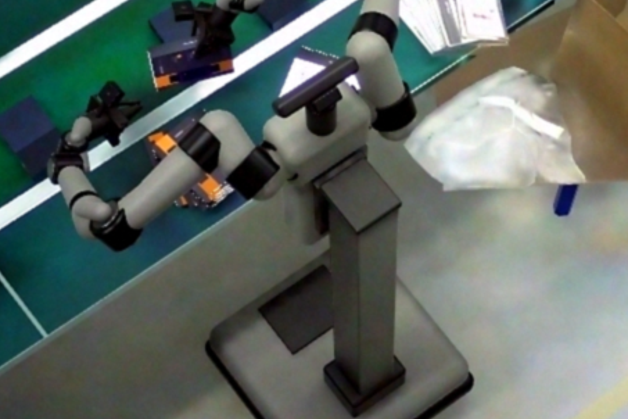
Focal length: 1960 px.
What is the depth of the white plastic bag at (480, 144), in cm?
475.6
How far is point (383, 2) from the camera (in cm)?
381.7
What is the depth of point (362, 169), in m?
3.824
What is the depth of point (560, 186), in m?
5.064
